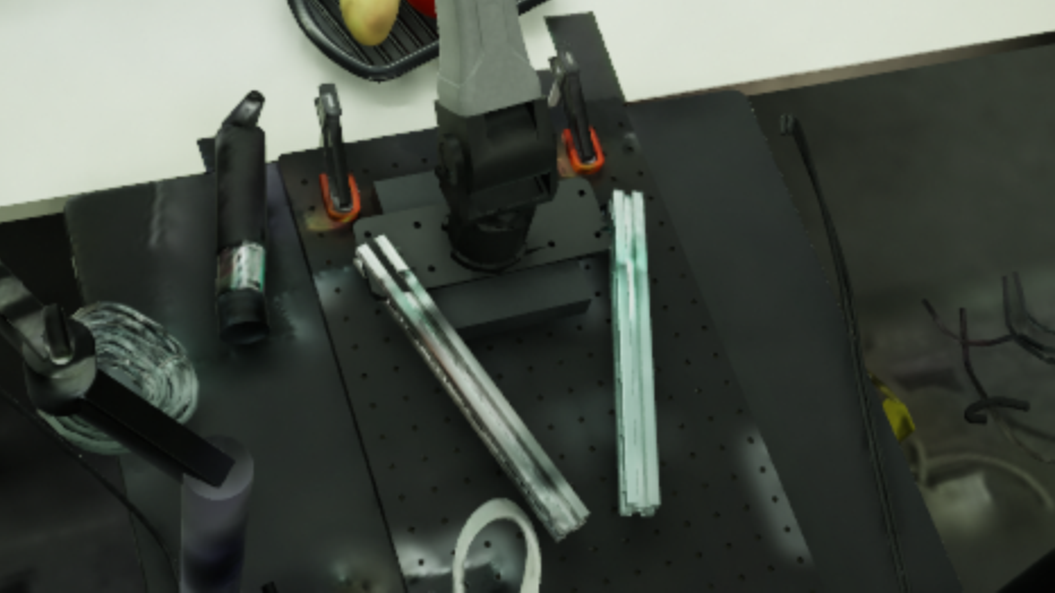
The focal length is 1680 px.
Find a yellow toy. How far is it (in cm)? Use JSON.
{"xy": [374, 12], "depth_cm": 150.0}
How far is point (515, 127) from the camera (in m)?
1.23
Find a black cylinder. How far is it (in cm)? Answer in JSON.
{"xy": [245, 220], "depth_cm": 129.9}
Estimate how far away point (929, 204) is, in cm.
256.1
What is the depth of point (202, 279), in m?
1.31
